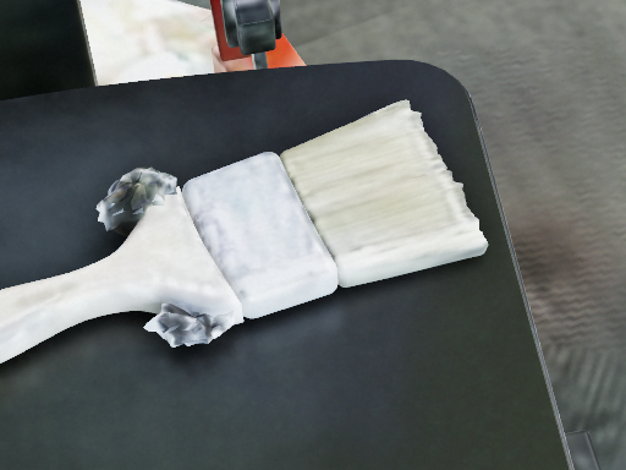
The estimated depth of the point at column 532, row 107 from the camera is 149.8 centimetres.
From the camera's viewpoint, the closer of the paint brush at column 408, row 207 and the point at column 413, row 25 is the paint brush at column 408, row 207.
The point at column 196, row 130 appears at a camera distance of 59.6 centimetres.
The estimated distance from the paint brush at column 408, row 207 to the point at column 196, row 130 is 8.1 centimetres.
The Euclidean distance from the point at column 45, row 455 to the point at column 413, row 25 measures 107.6 centimetres.
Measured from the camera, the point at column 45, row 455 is 52.5 centimetres away.
